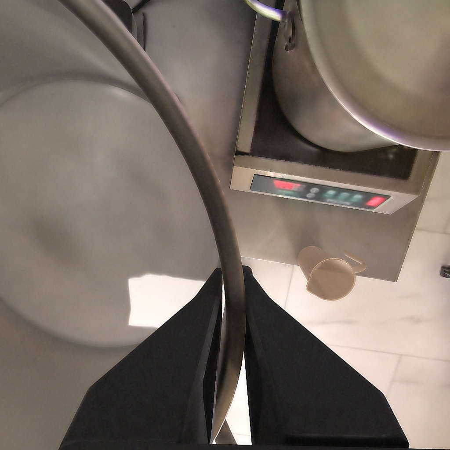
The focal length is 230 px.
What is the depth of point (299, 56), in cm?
24.9
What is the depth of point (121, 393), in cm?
4.0
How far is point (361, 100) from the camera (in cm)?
19.9
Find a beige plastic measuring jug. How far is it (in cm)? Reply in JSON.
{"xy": [315, 265], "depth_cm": 45.9}
